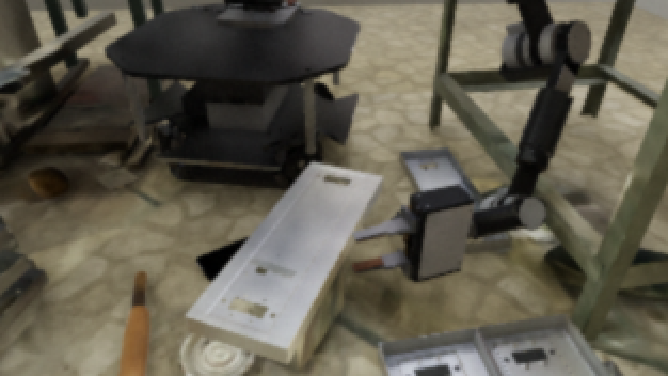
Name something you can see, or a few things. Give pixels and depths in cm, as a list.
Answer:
- silver metal channel plate (299, 244): 68.3 cm

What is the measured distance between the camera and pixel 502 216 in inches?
28.66

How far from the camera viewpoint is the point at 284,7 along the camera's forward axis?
48.19 inches

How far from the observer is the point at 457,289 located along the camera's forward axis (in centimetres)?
89.3

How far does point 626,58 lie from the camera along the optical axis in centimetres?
193.0

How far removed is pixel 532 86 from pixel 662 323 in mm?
775

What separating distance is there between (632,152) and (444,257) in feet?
3.01

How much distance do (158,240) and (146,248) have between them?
32 mm

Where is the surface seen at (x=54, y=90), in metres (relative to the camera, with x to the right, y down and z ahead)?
(-0.845, -0.297, 1.519)

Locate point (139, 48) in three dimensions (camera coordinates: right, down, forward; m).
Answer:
(-0.404, -0.297, 1.043)

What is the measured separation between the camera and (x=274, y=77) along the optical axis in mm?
909

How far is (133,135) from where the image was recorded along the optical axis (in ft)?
4.45

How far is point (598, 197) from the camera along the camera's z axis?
44.50 inches

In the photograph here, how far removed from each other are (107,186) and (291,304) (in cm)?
76.8

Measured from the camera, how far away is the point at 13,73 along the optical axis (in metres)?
1.01
